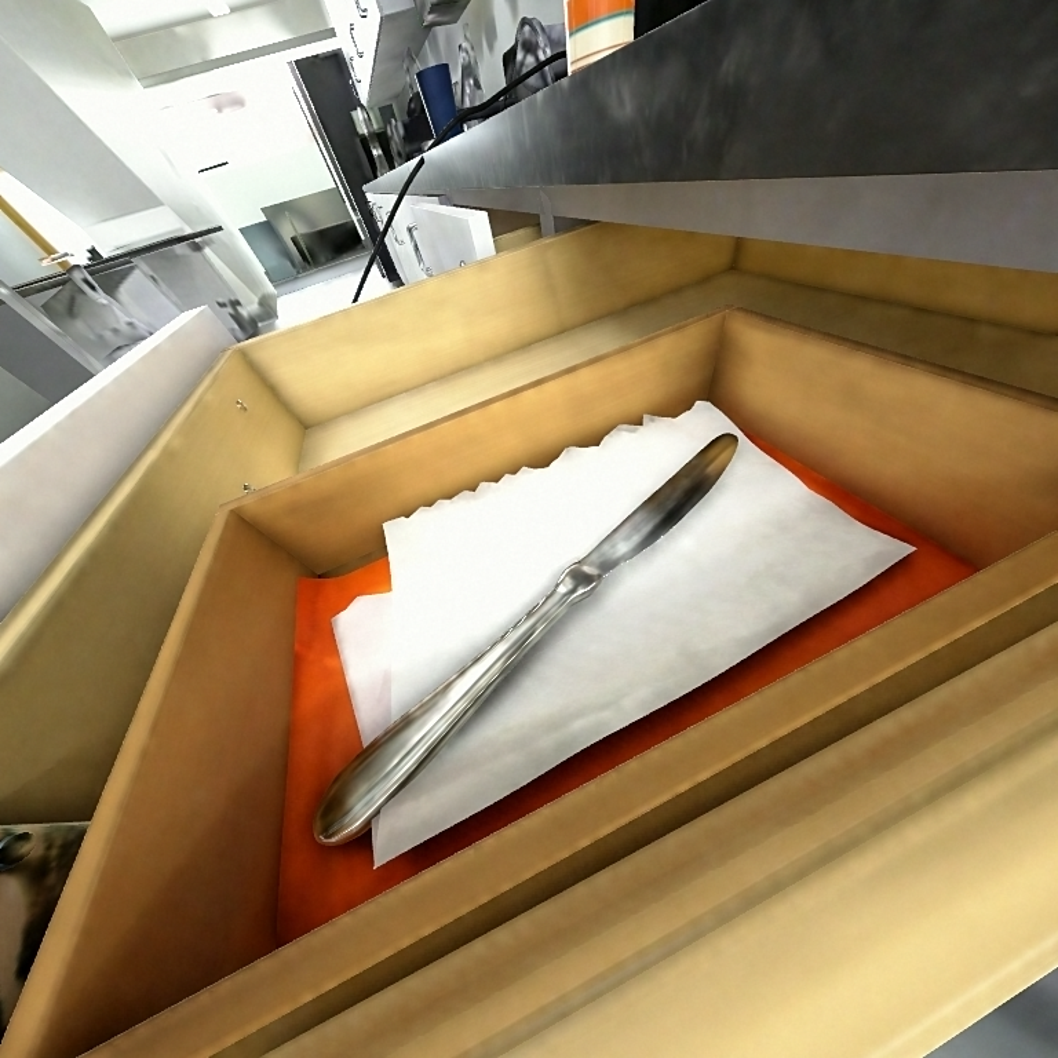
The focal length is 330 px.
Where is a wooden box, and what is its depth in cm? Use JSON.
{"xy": [177, 878], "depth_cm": 7.3}
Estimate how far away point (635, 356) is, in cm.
15.9
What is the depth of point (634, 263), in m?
0.315
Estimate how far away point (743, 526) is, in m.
0.139
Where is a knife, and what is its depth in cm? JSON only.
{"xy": [456, 701], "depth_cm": 10.9}
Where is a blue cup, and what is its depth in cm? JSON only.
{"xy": [438, 104], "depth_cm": 73.4}
